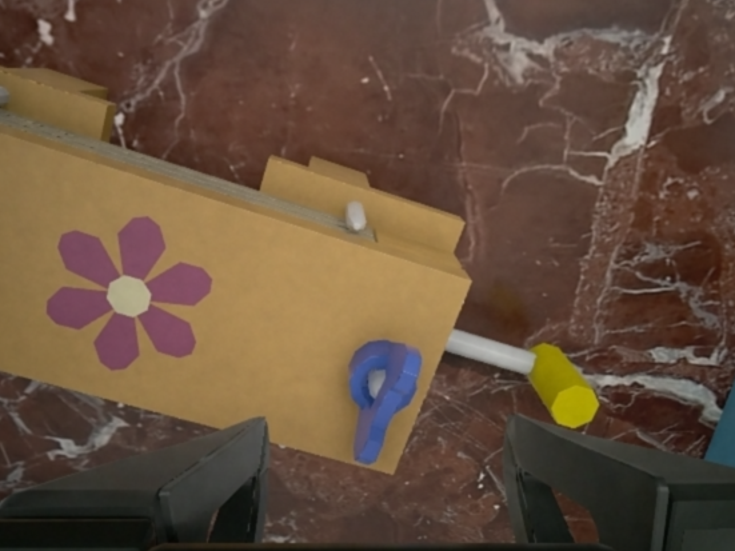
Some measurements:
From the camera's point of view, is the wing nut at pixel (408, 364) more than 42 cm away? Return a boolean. False
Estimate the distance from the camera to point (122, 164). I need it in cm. Around 19.5 cm.
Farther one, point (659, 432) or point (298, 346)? I think point (659, 432).
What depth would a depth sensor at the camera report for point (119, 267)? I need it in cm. 19.6 cm, roughly.
